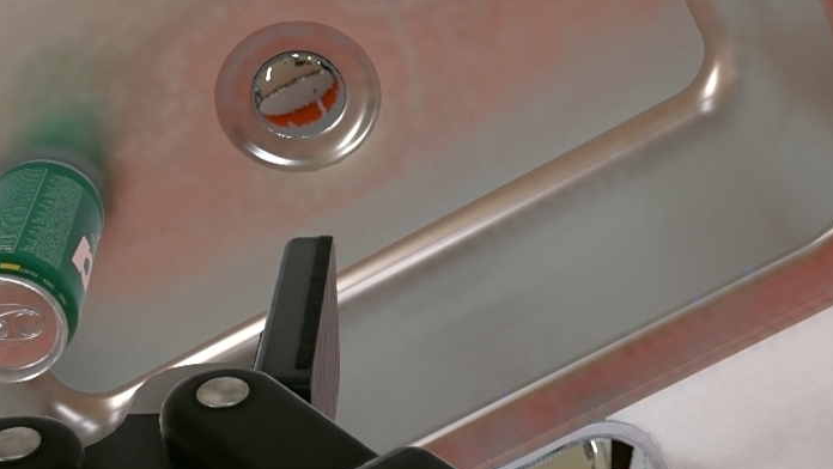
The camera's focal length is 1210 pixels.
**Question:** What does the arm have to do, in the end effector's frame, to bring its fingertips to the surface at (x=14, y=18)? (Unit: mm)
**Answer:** left: 209 mm; down: 62 mm; forward: 357 mm

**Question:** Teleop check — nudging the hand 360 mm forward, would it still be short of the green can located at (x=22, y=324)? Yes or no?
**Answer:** no

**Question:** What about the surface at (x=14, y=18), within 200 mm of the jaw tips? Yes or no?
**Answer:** no

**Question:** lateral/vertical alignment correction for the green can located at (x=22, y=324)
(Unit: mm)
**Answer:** left: 189 mm; down: 164 mm

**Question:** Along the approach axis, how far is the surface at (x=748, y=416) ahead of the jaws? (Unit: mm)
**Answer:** 296 mm

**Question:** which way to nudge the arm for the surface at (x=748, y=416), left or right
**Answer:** right

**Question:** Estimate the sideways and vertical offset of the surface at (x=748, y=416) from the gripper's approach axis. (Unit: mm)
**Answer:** right: 112 mm; down: 225 mm

